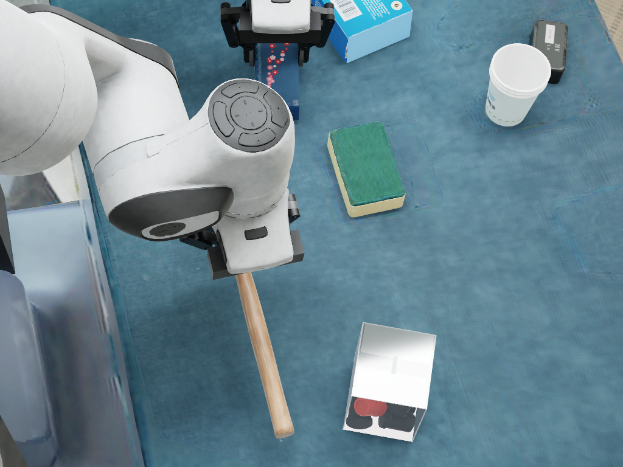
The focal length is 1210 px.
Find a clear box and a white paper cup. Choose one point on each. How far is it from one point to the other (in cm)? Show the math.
Clear box: pixel (381, 406), depth: about 124.8 cm
White paper cup: pixel (518, 70), depth: about 150.8 cm
Difference in the image plane: about 42.5 cm
Depth difference = 150.8 - 124.8 = 26.0 cm
Total distance = sqrt(difference in the image plane^2 + depth difference^2) = sqrt(42.5^2 + 26.0^2) = 49.8 cm
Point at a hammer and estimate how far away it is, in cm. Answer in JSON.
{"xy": [274, 399], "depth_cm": 127.1}
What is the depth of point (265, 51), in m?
1.506
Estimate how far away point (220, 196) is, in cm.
104.4
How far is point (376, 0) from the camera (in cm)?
153.9
